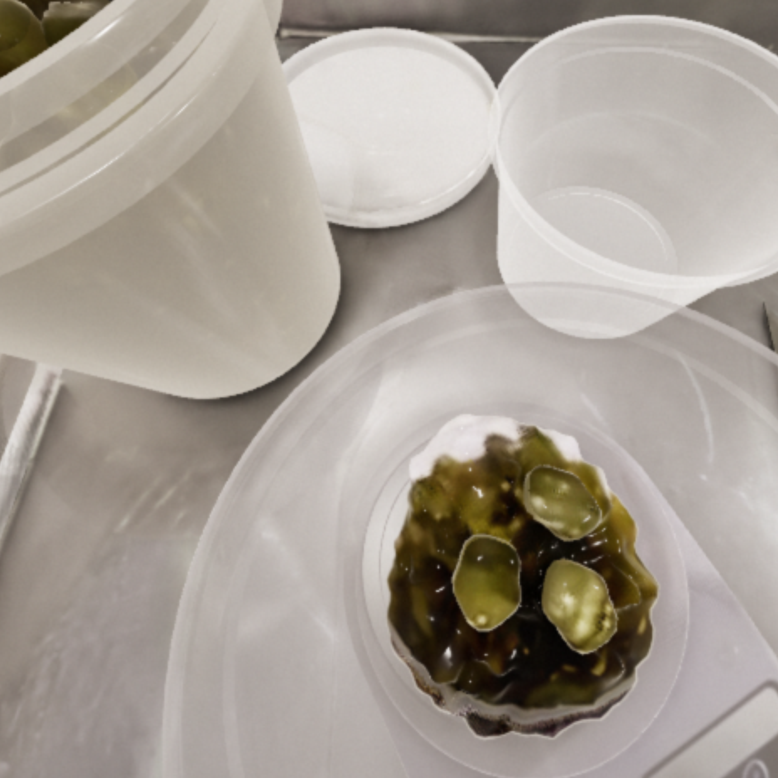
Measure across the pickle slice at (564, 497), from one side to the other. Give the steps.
Actual span ≈ 2.3 cm
Opposite edges: (536, 520), (583, 483)
Apparent span = √((583 - 536)² + (520 - 483)²) = 60 px
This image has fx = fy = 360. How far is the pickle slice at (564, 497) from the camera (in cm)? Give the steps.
Distance = focal length · actual span / apparent span = 360 · 2.3 / 60 = 13.8 cm
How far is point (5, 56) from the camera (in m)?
0.091
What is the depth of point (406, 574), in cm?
14.2
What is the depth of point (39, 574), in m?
0.198
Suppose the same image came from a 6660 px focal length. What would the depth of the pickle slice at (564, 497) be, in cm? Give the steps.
Distance = focal length · actual span / apparent span = 6660 · 2.3 / 60 = 255.3 cm
